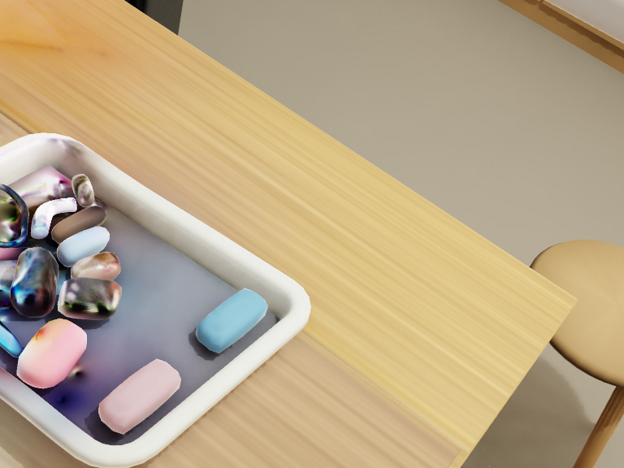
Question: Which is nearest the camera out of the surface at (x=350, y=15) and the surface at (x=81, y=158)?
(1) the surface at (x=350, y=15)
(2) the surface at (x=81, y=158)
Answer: 2

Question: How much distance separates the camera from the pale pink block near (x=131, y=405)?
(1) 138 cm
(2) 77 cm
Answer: 2

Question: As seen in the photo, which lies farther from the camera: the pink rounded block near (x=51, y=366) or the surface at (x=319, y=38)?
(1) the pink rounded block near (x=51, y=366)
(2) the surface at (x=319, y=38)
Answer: 2

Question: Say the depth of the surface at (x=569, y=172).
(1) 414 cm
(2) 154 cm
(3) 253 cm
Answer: 3

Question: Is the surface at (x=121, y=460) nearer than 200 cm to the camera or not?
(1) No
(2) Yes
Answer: 2

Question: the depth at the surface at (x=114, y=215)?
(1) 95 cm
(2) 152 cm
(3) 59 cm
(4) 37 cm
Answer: 1

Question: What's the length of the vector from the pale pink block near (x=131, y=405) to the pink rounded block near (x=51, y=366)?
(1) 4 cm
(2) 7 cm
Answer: 2

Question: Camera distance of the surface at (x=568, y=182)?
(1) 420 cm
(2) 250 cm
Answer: 2

